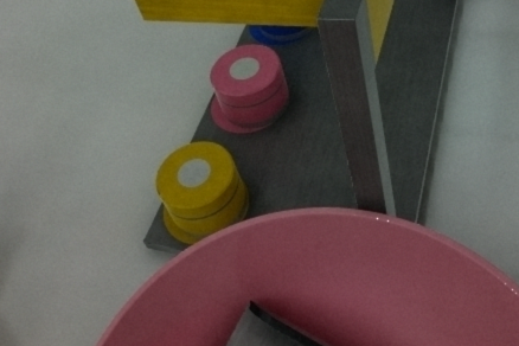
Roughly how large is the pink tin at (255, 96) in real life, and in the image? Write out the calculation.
Physical size ≈ 4.5 cm
Endpoints: (235, 47), (266, 124)
Size in pixels = √((266 - 235)² + (124 - 47)²) = 83 px
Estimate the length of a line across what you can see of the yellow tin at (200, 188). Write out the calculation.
Physical size ≈ 3.7 cm
Endpoints: (164, 205), (238, 171)
Size in pixels = √((238 - 164)² + (205 - 171)²) = 81 px
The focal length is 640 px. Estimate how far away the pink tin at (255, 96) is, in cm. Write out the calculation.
Distance = focal length · physical size / size in pixels = 640 · 4.5 / 83 = 34.7 cm
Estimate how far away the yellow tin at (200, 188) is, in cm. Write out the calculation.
Distance = focal length · physical size / size in pixels = 640 · 3.7 / 81 = 29.2 cm
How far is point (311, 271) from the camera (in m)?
0.235
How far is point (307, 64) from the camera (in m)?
0.364
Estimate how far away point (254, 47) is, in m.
0.346
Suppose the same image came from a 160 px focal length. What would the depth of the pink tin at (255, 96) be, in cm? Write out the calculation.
Distance = focal length · physical size / size in pixels = 160 · 4.5 / 83 = 8.7 cm
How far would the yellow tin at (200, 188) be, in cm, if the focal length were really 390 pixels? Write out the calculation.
Distance = focal length · physical size / size in pixels = 390 · 3.7 / 81 = 17.8 cm
